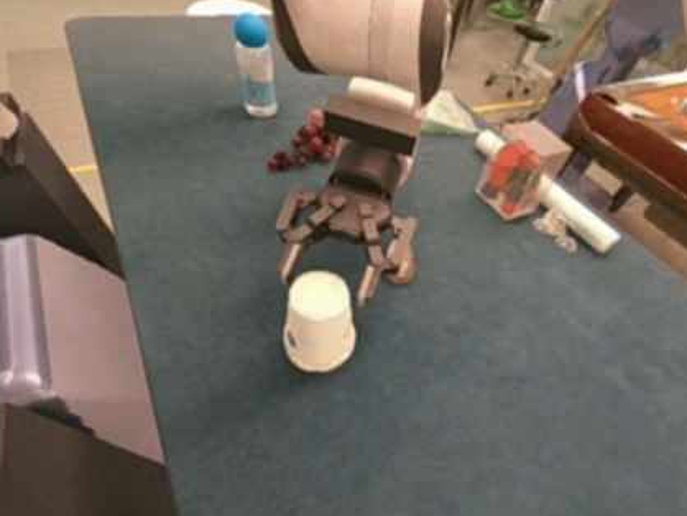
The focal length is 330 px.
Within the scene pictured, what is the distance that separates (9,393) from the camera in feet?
1.242

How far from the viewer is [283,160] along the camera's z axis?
55.9cm

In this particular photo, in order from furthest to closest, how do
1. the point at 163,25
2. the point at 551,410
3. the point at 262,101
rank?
the point at 163,25 > the point at 262,101 > the point at 551,410

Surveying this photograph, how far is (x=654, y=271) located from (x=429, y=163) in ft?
1.342

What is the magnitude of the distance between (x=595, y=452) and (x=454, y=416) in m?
0.152

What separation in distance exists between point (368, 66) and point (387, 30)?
38mm

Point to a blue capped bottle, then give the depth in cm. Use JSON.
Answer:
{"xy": [252, 74], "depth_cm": 60.9}

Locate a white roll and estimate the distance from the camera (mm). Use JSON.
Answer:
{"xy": [587, 225], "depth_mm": 490}

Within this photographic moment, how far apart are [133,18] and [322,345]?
96.7 cm

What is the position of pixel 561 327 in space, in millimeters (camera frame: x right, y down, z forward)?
(287, 93, 398)

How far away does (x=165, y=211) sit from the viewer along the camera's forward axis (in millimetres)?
490

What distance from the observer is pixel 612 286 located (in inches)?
17.63

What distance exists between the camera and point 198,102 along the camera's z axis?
0.677 meters

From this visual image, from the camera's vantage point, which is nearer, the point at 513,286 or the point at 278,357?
the point at 278,357

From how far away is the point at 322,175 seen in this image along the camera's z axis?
0.567 meters

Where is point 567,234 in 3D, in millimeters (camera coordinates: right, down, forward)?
(375, -37, 515)

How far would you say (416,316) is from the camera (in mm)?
400

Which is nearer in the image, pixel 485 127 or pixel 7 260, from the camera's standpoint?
pixel 7 260

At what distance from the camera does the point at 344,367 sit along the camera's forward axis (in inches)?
13.94

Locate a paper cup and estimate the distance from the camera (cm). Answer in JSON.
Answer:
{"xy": [321, 331], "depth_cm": 29.9}
